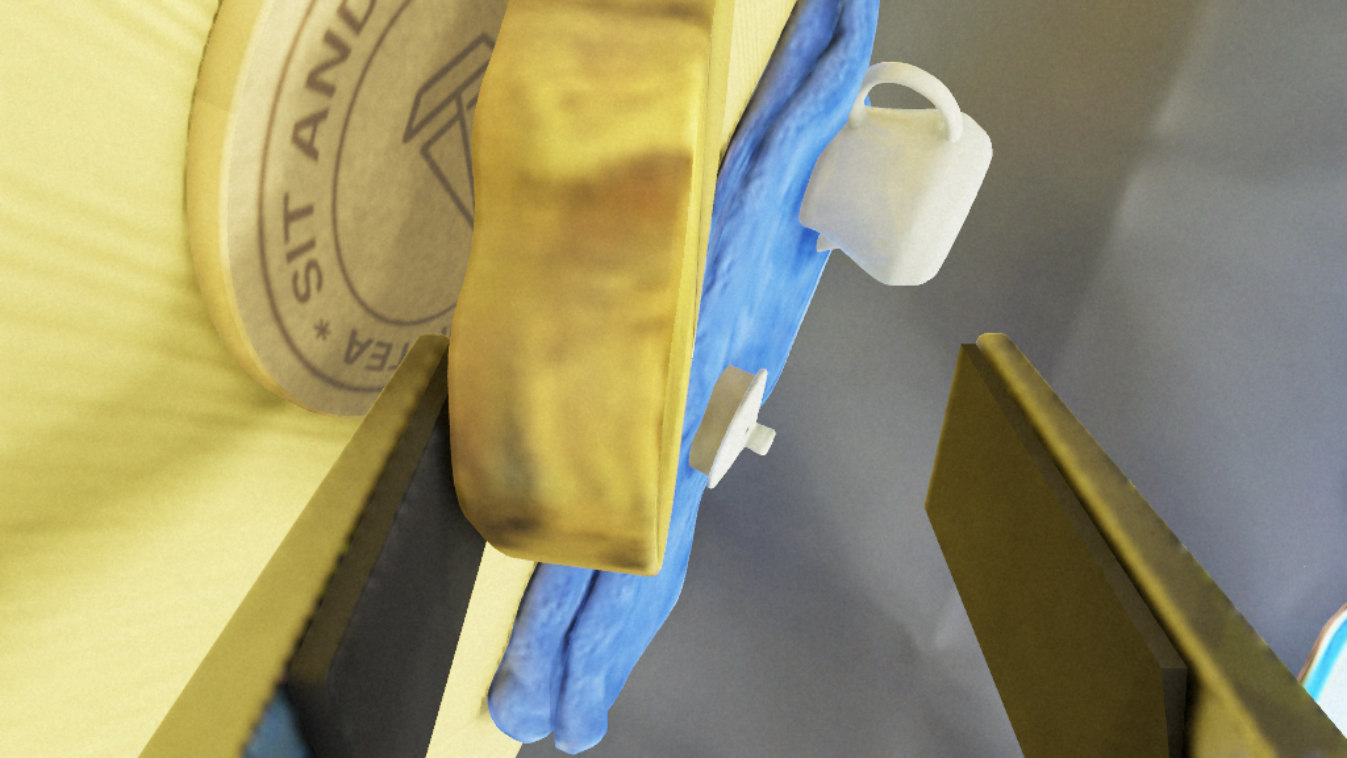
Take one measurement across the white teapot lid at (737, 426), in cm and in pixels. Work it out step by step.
Actual size ≈ 5.9 cm
Edge pixels: (715, 485), (760, 368)
Size in pixels = √((760 − 715)² + (485 − 368)²) = 125 px
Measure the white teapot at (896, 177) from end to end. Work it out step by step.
Actual size ≈ 8.6 cm
Edge pixels: (855, 261), (943, 84)
Size in pixels = √((943 − 855)² + (261 − 84)²) = 198 px
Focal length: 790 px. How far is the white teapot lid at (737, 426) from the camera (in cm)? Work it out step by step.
Distance = focal length × actual size / size in pixels = 790 × 5.9 / 125 = 37.3 cm
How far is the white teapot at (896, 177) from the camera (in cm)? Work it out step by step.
Distance = focal length × actual size / size in pixels = 790 × 8.6 / 198 = 34.3 cm
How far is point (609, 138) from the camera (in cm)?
8.2
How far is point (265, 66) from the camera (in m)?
0.086
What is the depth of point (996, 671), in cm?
9.1
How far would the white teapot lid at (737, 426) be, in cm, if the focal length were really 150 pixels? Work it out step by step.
Distance = focal length × actual size / size in pixels = 150 × 5.9 / 125 = 7.1 cm
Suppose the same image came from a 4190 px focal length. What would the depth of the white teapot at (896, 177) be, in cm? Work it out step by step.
Distance = focal length × actual size / size in pixels = 4190 × 8.6 / 198 = 182.0 cm
